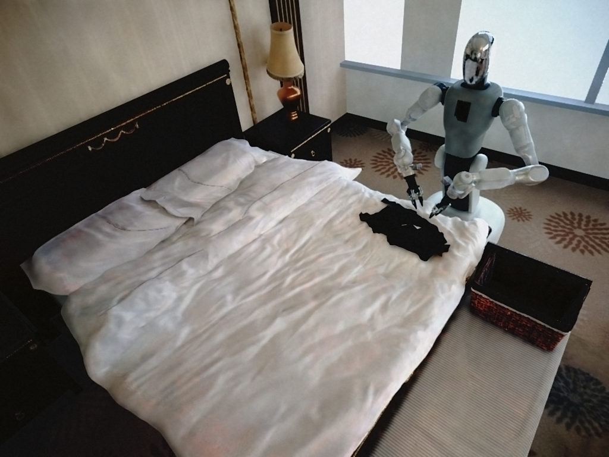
Operator: If I drew a straight line from the point at (x=109, y=365) to the white duvet at (x=323, y=333), how long would it be?
A: 0.98 metres
B: 0.24 metres
C: 0.49 metres
Robot: A: 0.98 metres
Operator: Looking at this photo, what's the depth of the point at (x=109, y=365)?
A: 1.78 metres
B: 3.06 metres
C: 1.04 metres
Robot: A: 1.78 metres
Operator: Camera distance of the white duvet at (x=323, y=333)?
A: 1.76 metres
B: 1.24 metres
C: 0.88 metres
D: 2.49 metres
Robot: A: 1.76 metres
